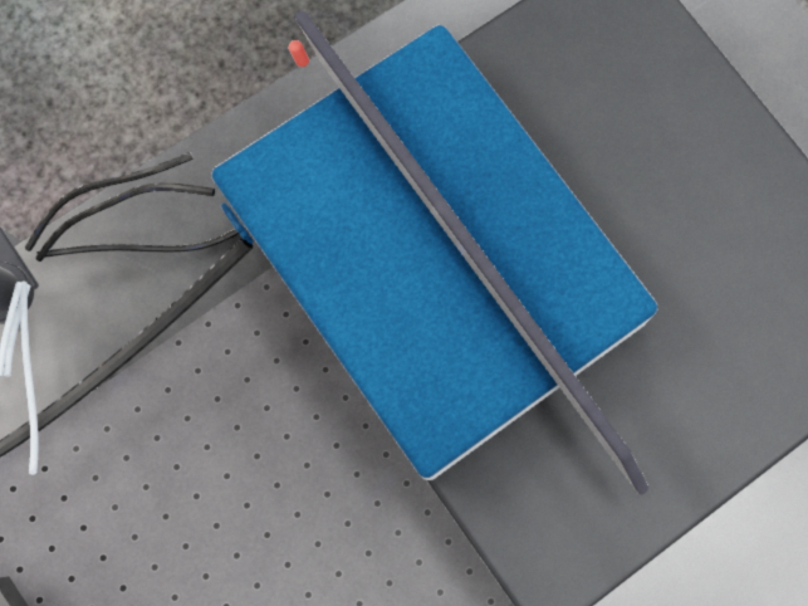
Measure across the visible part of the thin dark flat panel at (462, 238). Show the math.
Actual size ≈ 35.2 cm
Opposite edges: (296, 13), (648, 491)
Apparent size = √((648 − 296)² + (491 − 13)²) = 594 px
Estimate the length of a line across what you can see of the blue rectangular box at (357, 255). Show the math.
Actual size ≈ 23.0 cm
Opposite edges: (268, 133), (491, 436)
Apparent size = √((491 − 268)² + (436 − 133)²) = 376 px
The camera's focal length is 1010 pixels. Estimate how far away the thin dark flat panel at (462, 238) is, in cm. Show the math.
Depth = focal length × actual size / apparent size = 1010 × 35.2 / 594 = 59.9 cm
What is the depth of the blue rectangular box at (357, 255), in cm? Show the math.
Depth = focal length × actual size / apparent size = 1010 × 23.0 / 376 = 61.8 cm
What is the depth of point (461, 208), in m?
0.619
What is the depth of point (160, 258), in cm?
76.9
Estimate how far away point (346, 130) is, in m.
0.627
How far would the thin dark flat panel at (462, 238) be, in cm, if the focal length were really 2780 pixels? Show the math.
Depth = focal length × actual size / apparent size = 2780 × 35.2 / 594 = 164.7 cm
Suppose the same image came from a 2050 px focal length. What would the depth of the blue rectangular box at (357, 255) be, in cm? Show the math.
Depth = focal length × actual size / apparent size = 2050 × 23.0 / 376 = 125.4 cm
